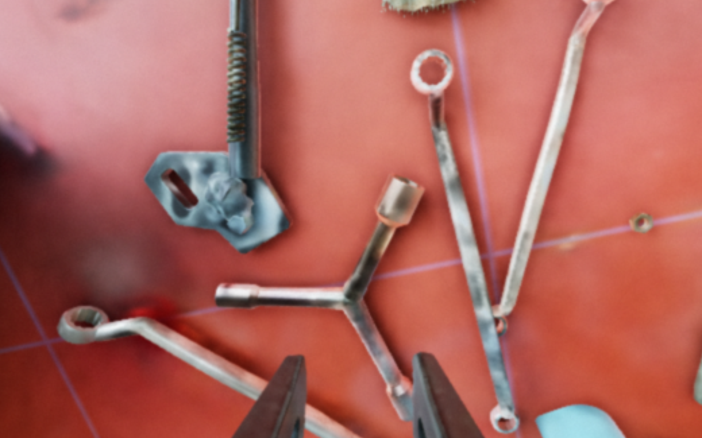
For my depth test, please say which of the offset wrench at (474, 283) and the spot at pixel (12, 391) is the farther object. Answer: Of the offset wrench at (474, 283) and the spot at pixel (12, 391), the camera is farther from the spot at pixel (12, 391).
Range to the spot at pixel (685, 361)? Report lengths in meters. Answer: Looking through the camera, the spot at pixel (685, 361) is about 0.22 meters away.
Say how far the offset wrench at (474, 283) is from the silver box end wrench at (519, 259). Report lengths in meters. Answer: The distance of the offset wrench at (474, 283) from the silver box end wrench at (519, 259) is about 0.03 meters.
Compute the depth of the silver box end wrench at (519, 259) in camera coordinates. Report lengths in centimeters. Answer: The distance from the camera to the silver box end wrench at (519, 259) is 19 centimeters.
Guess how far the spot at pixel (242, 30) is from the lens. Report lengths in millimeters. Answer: The spot at pixel (242, 30) sits 172 millimeters from the camera.
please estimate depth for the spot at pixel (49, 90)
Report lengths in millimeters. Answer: The depth of the spot at pixel (49, 90) is 207 millimeters.
